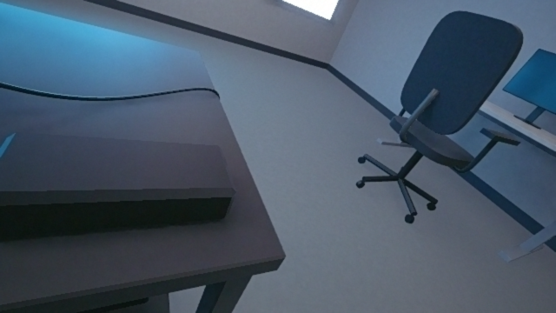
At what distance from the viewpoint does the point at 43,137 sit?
163 millimetres

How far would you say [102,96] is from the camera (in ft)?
0.921

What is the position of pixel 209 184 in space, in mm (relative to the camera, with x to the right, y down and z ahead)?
(-50, 21, 182)

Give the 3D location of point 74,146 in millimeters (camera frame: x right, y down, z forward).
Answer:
(-135, -7, 166)

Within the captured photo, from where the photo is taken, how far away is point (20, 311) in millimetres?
126

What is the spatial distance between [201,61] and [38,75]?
0.836ft

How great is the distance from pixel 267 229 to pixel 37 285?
0.143 metres

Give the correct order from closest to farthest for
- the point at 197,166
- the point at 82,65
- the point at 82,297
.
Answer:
the point at 82,297 < the point at 197,166 < the point at 82,65

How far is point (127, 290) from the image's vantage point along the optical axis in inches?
5.84

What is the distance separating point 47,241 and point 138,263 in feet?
0.174

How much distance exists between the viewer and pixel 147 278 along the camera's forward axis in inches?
5.98

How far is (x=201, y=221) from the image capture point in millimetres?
198

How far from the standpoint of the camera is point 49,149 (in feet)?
0.518

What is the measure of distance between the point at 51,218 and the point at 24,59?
10.09 inches

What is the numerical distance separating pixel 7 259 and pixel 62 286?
33 mm

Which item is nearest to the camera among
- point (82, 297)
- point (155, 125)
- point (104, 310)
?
point (82, 297)

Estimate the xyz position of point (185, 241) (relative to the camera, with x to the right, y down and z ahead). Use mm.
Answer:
(-66, 61, 180)

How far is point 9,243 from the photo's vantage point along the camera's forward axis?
0.463 feet

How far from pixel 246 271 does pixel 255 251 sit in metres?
0.016

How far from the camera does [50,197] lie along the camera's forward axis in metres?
0.136

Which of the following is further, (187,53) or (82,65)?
(187,53)

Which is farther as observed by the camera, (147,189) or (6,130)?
(6,130)

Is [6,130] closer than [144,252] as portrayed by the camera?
No
